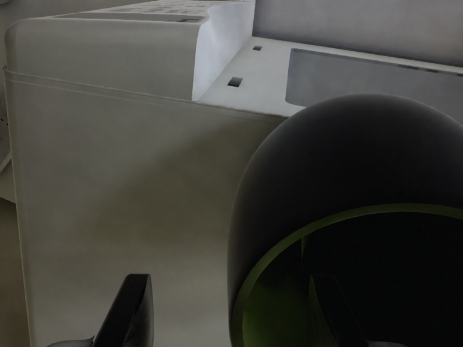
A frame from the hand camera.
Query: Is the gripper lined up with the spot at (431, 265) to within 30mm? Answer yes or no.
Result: No
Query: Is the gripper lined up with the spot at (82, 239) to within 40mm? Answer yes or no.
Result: No
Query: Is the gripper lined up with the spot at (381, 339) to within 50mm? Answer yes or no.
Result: No
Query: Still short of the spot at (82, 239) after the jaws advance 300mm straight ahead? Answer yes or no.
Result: No
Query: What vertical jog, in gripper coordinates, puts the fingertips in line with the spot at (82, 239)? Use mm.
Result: Go 30mm down.
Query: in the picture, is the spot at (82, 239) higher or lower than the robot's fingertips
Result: The spot at (82, 239) is higher in the picture.
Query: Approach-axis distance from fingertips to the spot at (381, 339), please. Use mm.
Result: 48mm ahead.
